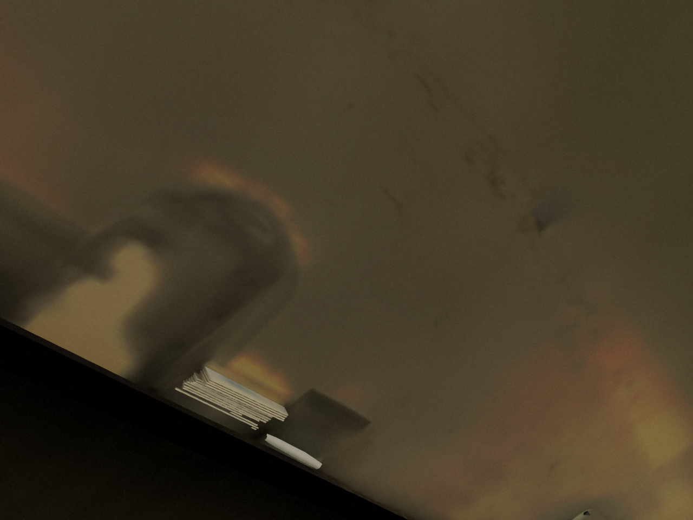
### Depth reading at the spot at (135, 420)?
74.6 centimeters

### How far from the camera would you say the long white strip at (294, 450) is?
88.8 centimeters

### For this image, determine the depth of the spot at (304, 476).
91.0 centimeters

